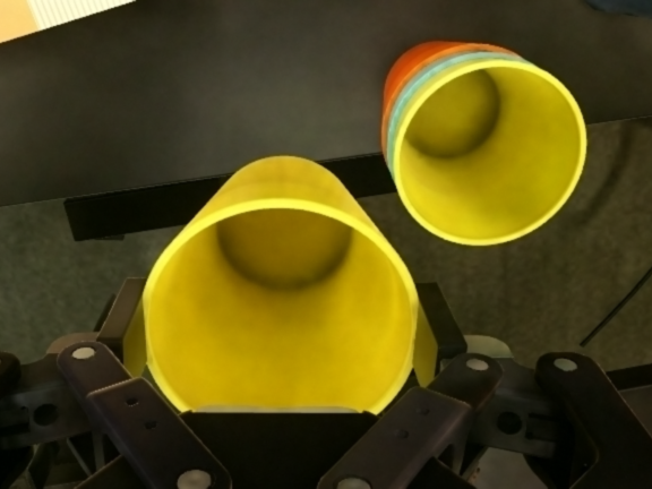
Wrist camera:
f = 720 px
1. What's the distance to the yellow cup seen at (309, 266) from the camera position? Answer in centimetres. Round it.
28 centimetres
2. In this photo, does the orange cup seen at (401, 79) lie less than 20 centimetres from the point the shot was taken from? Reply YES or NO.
NO
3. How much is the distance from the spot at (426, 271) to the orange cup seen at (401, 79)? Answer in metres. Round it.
0.97 metres
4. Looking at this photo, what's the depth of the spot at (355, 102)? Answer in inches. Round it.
16 inches
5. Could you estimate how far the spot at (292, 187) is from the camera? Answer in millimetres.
202 millimetres
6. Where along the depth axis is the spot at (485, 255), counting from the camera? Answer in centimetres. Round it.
128 centimetres
